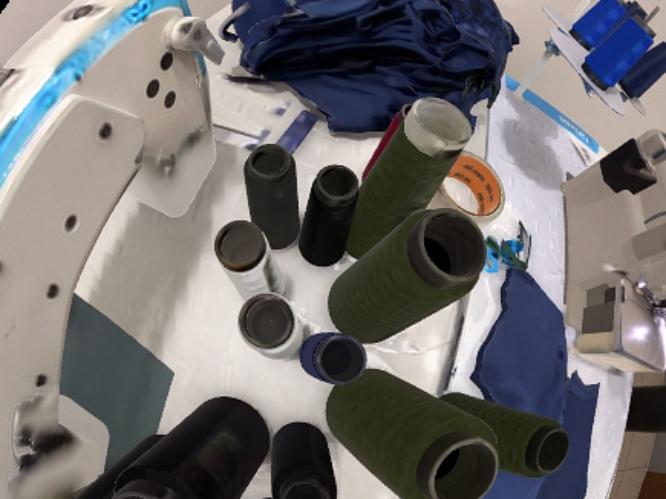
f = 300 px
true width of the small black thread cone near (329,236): 3cm
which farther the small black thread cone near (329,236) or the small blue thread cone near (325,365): the small black thread cone
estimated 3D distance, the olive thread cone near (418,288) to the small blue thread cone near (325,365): 9cm
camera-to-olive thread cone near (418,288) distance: 13cm
